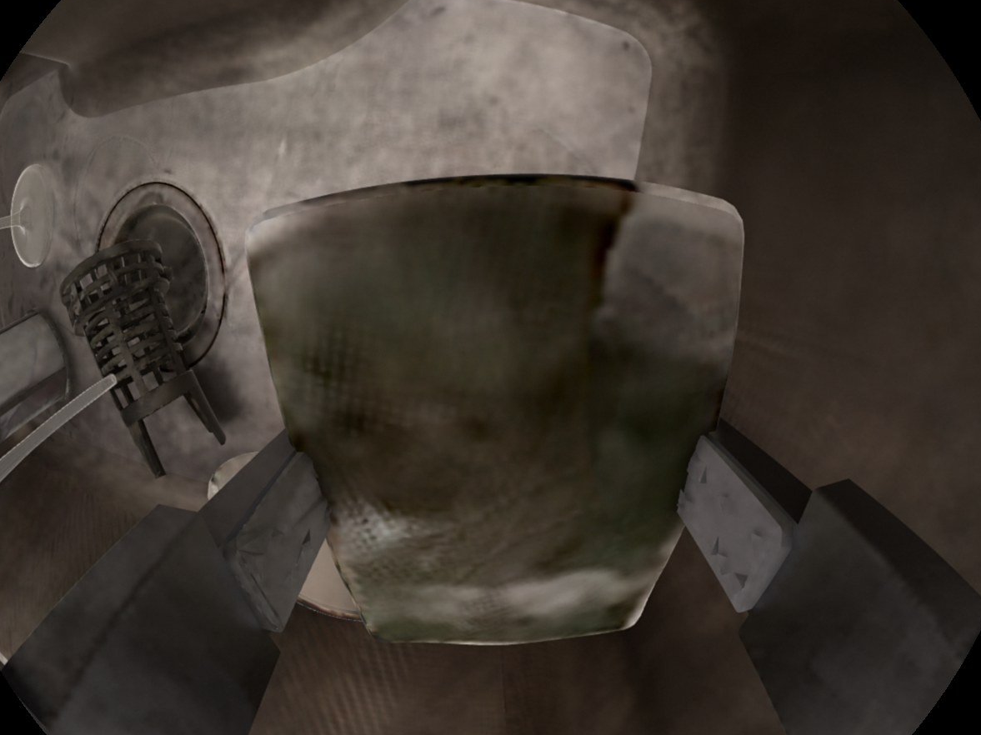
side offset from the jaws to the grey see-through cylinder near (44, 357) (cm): 32.0 to the left
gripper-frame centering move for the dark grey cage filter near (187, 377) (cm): 16.1 to the left; 2.2 down
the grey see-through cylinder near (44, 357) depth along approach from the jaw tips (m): 0.082
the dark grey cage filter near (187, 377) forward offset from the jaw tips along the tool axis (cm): 9.3
